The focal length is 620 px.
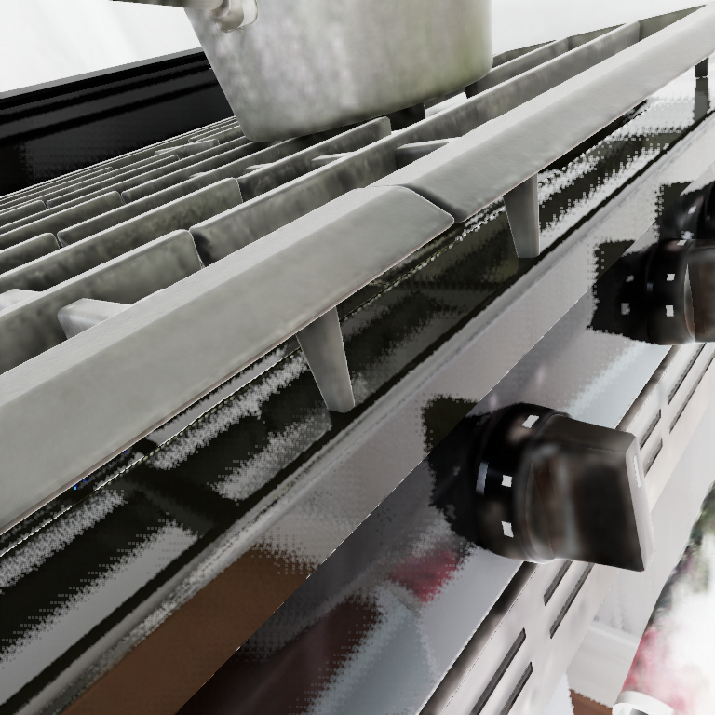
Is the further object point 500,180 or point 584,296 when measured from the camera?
point 584,296

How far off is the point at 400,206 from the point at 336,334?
0.136 ft

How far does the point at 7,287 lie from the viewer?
199 mm

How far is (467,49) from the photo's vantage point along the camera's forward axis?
1.069 feet

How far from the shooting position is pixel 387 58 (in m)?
0.306

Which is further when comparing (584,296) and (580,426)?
(584,296)

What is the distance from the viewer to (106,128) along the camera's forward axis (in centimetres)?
65.3

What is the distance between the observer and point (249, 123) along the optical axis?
13.89 inches

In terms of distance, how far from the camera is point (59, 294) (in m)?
0.163

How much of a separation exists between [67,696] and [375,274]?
0.322 ft

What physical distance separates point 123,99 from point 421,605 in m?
0.644

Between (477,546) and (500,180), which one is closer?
(500,180)

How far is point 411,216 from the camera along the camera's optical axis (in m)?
0.157

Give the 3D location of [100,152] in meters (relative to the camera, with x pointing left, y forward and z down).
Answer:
(0.269, 0.650, -0.214)

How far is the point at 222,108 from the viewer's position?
2.466ft

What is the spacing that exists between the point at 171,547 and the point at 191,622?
1.4 cm

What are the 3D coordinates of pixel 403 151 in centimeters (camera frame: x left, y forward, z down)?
(-1.8, 24.8, -8.2)
